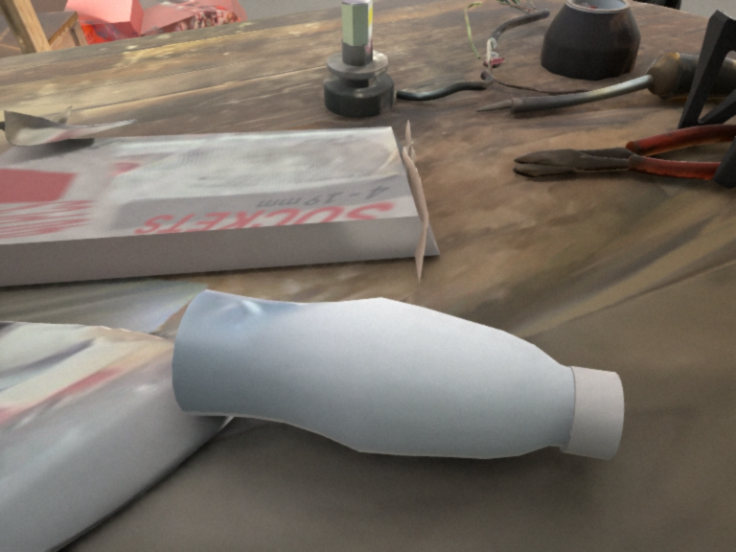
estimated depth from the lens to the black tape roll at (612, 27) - 44.8cm
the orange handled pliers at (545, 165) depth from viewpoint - 35.7cm
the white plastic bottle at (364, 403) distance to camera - 17.9cm
